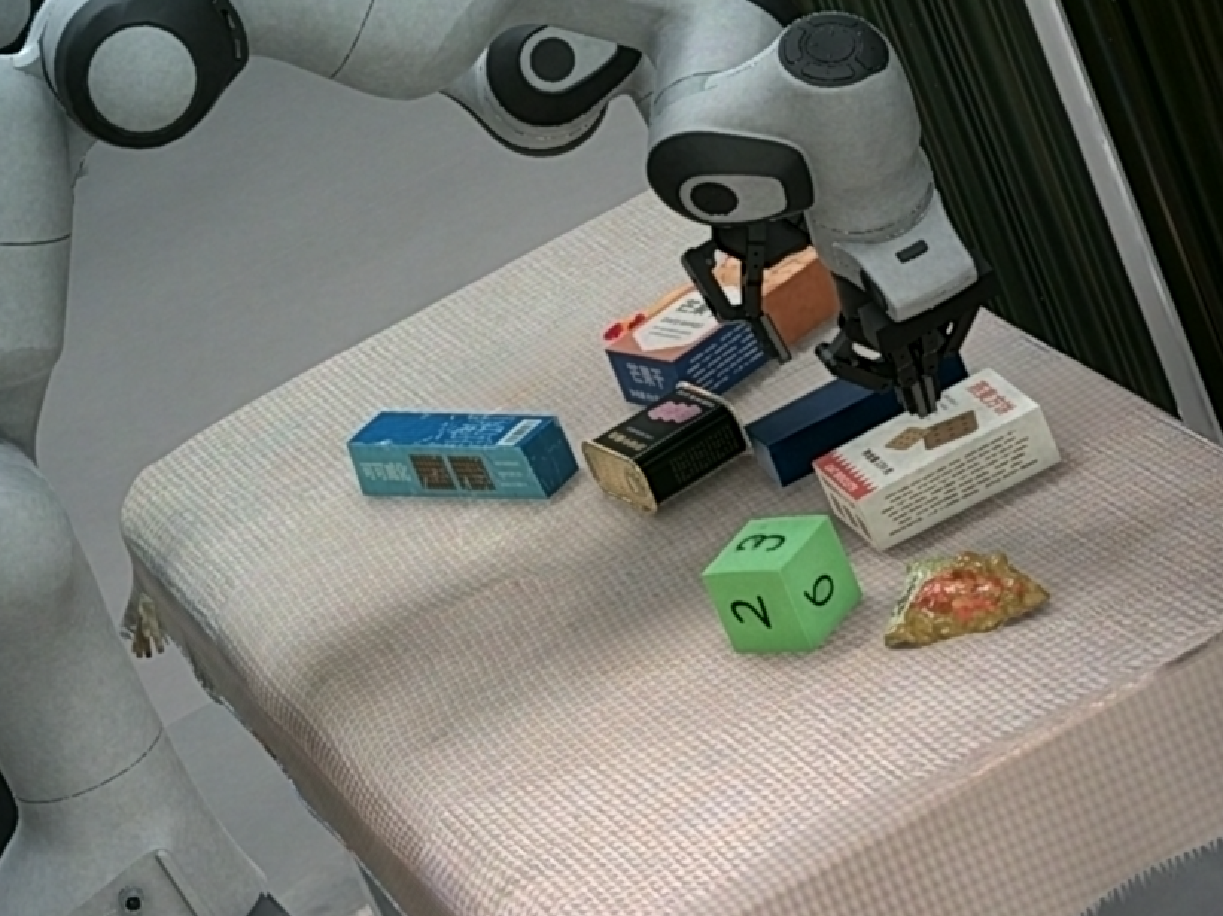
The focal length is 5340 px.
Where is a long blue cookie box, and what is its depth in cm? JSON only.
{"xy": [417, 466], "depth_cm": 411.6}
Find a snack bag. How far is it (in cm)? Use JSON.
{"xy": [979, 596], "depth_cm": 359.1}
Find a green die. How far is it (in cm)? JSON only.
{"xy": [770, 572], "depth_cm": 363.6}
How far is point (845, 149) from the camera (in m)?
3.450
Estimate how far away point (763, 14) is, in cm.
353.1
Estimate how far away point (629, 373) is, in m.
4.117
